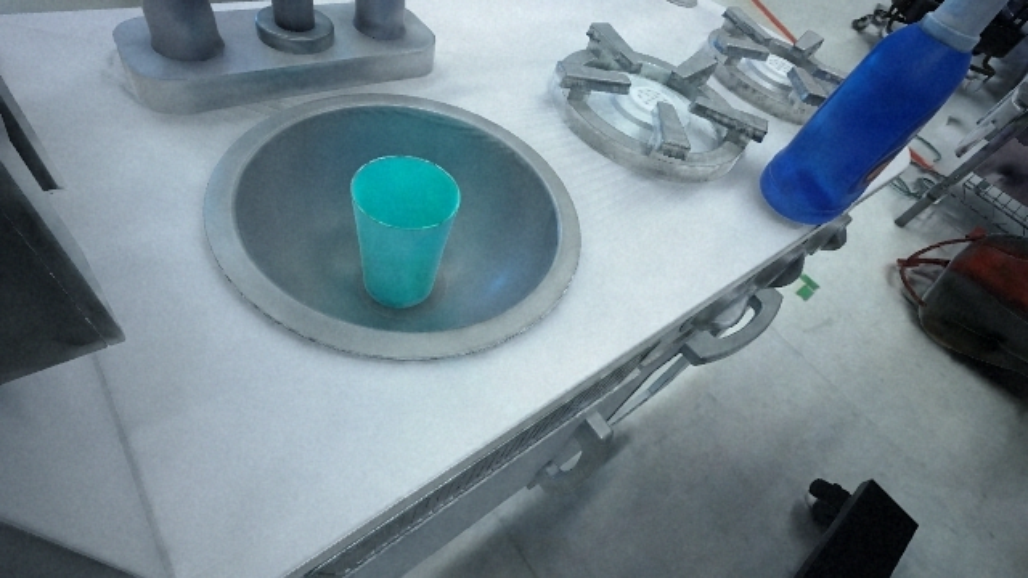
### Would you mind estimating how wide the teal cup is? Use millimeters.
43

### Would you mind estimating how wide the blue detergent bottle near x=876, y=90 is? Use millimeters.
46

### What would a ruler say the teal cup is, lengthwise? Use millimeters.
76

### depth of the blue detergent bottle near x=876, y=90
Use millimeters.
234

### What is the distance between the camera and the teal cup? Use millimeters.
252

